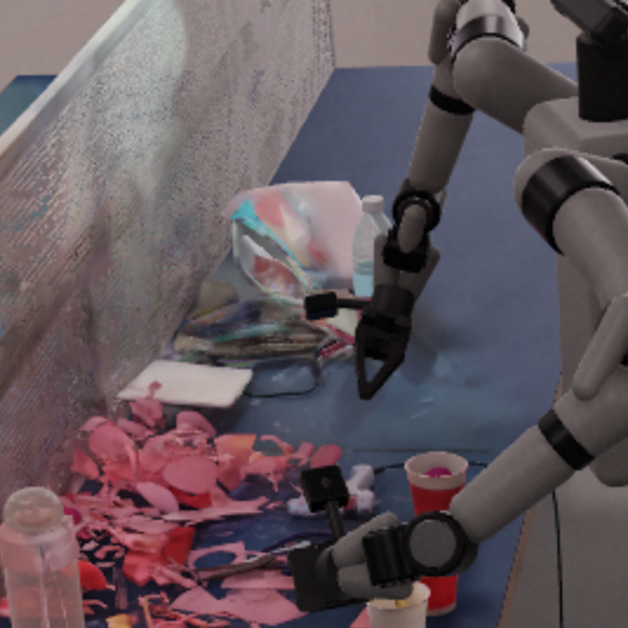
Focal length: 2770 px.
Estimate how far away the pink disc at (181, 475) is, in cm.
351.2
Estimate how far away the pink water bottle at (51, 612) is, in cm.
319.3
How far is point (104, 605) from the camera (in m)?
3.240
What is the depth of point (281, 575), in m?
3.322
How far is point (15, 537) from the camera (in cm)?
311.2
